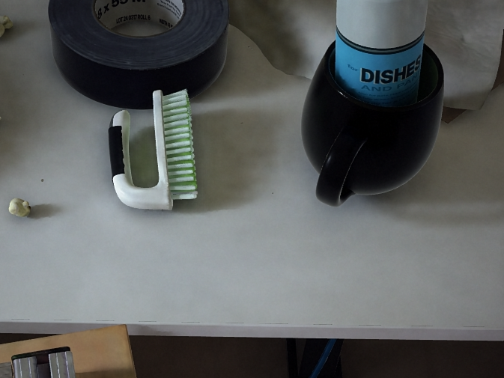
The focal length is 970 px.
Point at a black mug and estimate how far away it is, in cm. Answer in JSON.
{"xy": [339, 127], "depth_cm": 70.0}
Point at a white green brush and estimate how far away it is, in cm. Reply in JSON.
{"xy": [176, 179], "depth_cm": 73.9}
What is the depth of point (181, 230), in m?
0.740
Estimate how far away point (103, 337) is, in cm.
67.4
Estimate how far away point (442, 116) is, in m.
0.830
